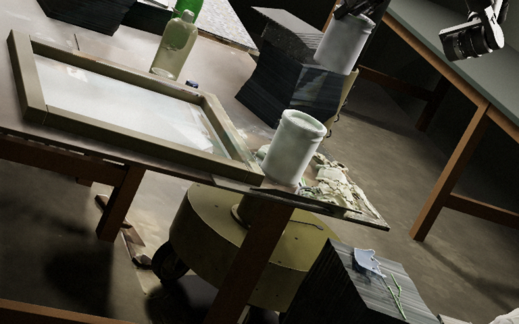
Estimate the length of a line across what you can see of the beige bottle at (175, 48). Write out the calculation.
Physical size ≈ 8.0 cm
Edge pixels: (160, 43), (189, 54)
Size in pixels = √((189 - 160)² + (54 - 43)²) = 31 px
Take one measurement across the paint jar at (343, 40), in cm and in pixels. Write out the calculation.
Physical size ≈ 10.3 cm
Edge pixels: (325, 31), (361, 50)
Size in pixels = √((361 - 325)² + (50 - 31)²) = 41 px
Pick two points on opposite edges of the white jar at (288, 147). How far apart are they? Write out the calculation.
Physical size ≈ 10.2 cm
Edge pixels: (272, 139), (310, 158)
Size in pixels = √((310 - 272)² + (158 - 139)²) = 42 px
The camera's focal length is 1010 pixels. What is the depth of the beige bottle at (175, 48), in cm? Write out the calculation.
Distance from the camera = focal length · physical size / size in pixels = 1010 · 8.0 / 31 = 260.6 cm
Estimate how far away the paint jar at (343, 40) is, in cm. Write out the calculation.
Distance from the camera = focal length · physical size / size in pixels = 1010 · 10.3 / 41 = 253.7 cm
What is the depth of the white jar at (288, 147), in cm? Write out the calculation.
Distance from the camera = focal length · physical size / size in pixels = 1010 · 10.2 / 42 = 245.3 cm
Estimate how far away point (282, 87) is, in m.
2.769
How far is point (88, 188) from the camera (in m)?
3.874
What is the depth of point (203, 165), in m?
2.233
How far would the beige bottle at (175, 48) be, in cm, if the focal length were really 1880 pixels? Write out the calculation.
Distance from the camera = focal length · physical size / size in pixels = 1880 · 8.0 / 31 = 485.2 cm
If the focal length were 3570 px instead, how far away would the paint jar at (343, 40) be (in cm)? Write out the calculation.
Distance from the camera = focal length · physical size / size in pixels = 3570 · 10.3 / 41 = 896.9 cm
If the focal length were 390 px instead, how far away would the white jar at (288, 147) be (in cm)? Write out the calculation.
Distance from the camera = focal length · physical size / size in pixels = 390 · 10.2 / 42 = 94.7 cm
